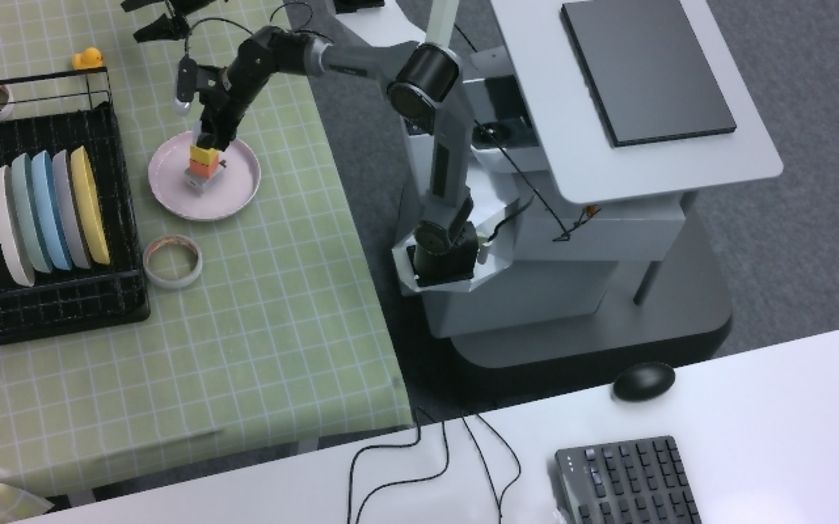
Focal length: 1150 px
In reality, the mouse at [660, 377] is 0.06 metres wide.
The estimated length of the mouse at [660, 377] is 0.10 metres.
